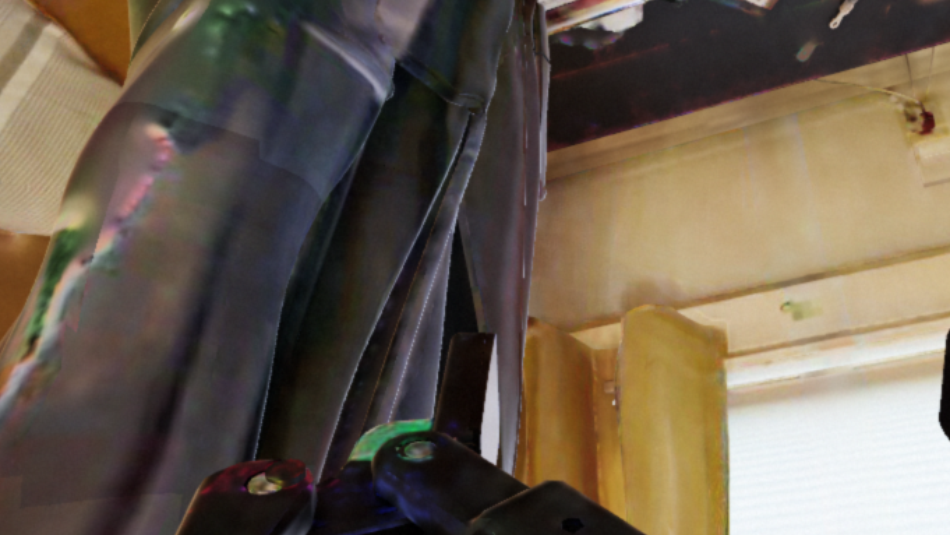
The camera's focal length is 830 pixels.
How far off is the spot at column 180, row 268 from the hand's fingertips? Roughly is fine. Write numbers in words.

twenty-four centimetres

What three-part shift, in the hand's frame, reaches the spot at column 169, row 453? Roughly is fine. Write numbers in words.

left sixteen centimetres / down eight centimetres / forward ten centimetres

